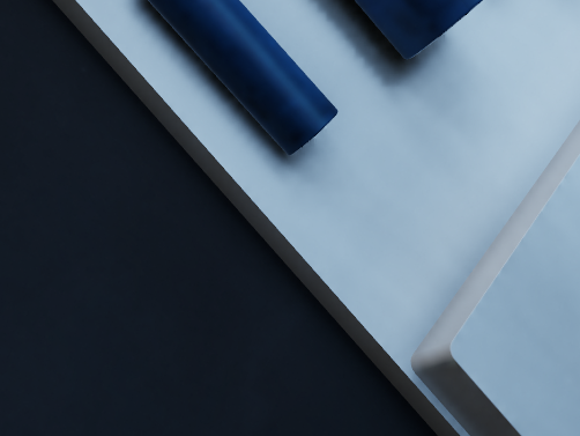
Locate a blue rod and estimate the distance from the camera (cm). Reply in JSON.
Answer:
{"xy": [276, 111], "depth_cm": 19.2}

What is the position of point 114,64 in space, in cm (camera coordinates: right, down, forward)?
(-3.8, -3.3, 19.3)

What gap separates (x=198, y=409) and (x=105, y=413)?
19 millimetres

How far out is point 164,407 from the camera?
0.174 metres

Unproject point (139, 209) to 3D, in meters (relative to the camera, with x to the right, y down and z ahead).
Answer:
(-0.031, -0.002, 0.186)

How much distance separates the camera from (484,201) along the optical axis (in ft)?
0.757

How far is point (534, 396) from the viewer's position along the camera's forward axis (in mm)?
198

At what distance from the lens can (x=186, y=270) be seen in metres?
0.187

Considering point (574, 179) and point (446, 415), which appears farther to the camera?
point (574, 179)

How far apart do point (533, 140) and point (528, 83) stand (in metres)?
0.018

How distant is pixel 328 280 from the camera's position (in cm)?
19.7

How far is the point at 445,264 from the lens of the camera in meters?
0.216

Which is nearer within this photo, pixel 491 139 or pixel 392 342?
pixel 392 342

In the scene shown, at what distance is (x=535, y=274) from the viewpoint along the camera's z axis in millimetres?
211

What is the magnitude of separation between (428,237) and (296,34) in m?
0.058

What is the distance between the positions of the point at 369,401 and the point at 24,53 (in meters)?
0.104

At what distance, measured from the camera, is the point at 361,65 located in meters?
0.225

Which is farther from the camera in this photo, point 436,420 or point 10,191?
point 436,420
